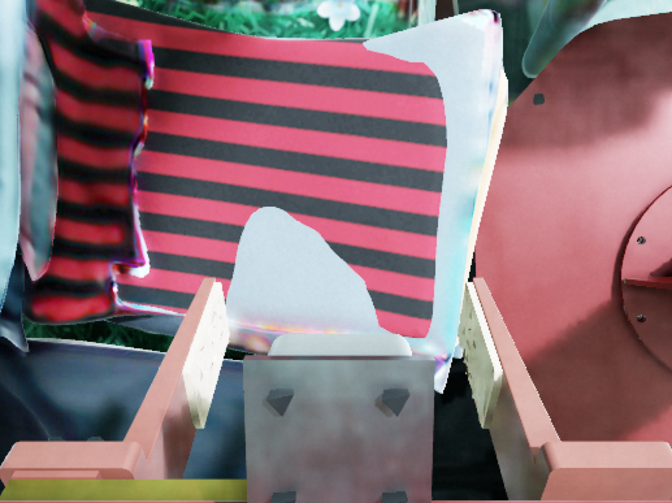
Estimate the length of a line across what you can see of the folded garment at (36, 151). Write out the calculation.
True size ≈ 15.1 cm
Edges: (36, 32), (37, 279)
Size in pixels = sqrt((37 - 36)^2 + (279 - 32)^2) = 247 px
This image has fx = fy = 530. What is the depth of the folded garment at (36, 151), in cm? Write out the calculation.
Distance from the camera = focal length * true size / size in pixels = 530 * 15.1 / 247 = 32.4 cm
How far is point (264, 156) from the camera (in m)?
0.320
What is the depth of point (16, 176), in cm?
32.7
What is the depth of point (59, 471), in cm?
10.1
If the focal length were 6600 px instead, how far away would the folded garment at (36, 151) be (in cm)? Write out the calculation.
Distance from the camera = focal length * true size / size in pixels = 6600 * 15.1 / 247 = 403.5 cm
